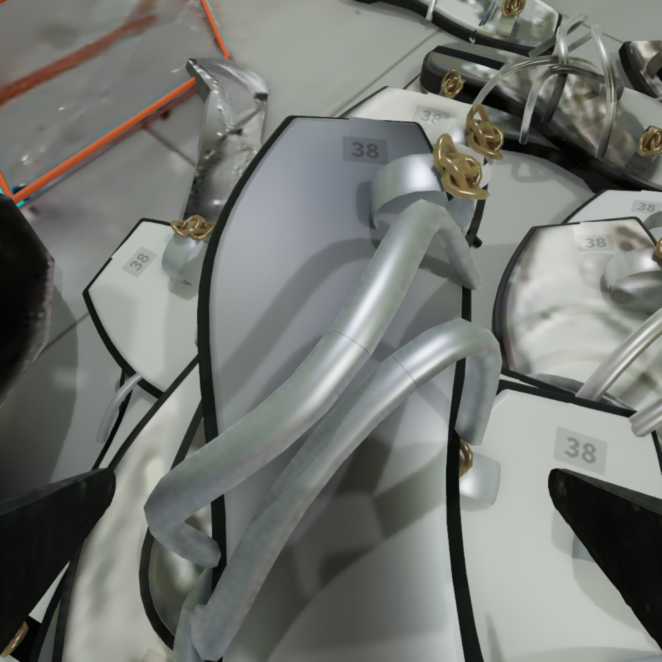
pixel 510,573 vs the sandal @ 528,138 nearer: Pixel 510,573.
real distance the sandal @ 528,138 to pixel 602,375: 0.261 m.
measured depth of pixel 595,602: 0.129 m.
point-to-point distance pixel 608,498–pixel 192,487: 0.071 m.
